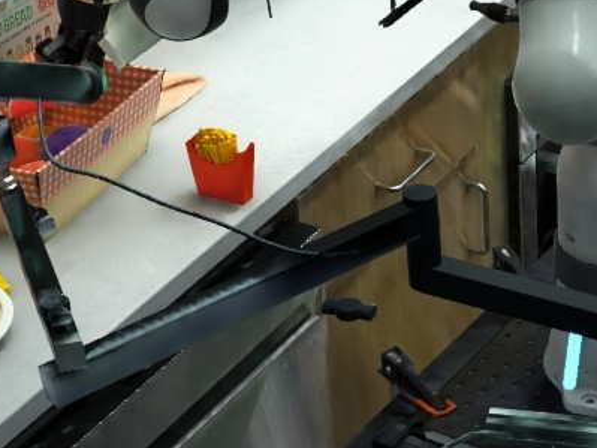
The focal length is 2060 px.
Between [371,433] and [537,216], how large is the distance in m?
0.98

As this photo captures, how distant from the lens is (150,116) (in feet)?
7.68

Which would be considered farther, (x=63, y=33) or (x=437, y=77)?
(x=437, y=77)

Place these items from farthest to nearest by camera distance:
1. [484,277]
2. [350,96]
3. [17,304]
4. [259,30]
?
1. [259,30]
2. [350,96]
3. [17,304]
4. [484,277]

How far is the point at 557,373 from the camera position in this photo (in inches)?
76.70

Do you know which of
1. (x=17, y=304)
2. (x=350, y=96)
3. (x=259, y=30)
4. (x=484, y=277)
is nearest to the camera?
(x=484, y=277)

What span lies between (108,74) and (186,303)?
0.90 meters

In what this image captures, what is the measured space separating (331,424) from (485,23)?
0.57 metres

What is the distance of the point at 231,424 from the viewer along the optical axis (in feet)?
7.39

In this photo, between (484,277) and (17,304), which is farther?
(17,304)

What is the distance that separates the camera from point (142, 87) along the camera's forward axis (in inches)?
90.38

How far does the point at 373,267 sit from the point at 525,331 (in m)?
0.48

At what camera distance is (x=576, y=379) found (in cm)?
192.7

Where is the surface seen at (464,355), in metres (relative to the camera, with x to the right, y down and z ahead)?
(0.169, 0.134, 2.098)

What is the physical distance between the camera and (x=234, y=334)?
7.258ft

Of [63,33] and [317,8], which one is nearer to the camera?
[63,33]

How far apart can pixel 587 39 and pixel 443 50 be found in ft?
2.79

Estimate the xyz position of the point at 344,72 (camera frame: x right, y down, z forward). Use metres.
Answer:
(0.057, -0.185, 2.529)

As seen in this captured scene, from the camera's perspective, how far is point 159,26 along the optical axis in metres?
2.03

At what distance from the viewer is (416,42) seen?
2589 millimetres

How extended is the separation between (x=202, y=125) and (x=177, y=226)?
240mm

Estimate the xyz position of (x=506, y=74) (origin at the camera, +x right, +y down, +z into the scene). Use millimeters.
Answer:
(281, -202, 2792)

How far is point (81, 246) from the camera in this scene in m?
2.21
